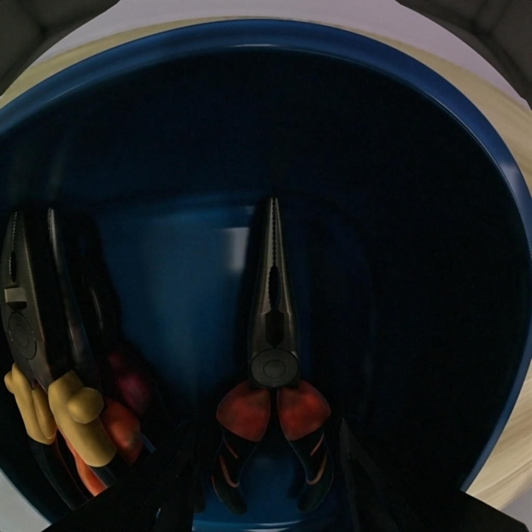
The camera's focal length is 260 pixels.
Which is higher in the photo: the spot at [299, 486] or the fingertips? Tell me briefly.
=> The fingertips are higher in the photo.
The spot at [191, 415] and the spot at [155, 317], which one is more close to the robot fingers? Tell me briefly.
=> Nearer: the spot at [191, 415]
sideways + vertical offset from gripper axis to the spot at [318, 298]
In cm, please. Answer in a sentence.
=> It needs 1.7 centimetres right and 4.8 centimetres up.
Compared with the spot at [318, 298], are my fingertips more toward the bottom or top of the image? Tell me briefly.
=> The fingertips are closer to the bottom edge than the spot at [318, 298].
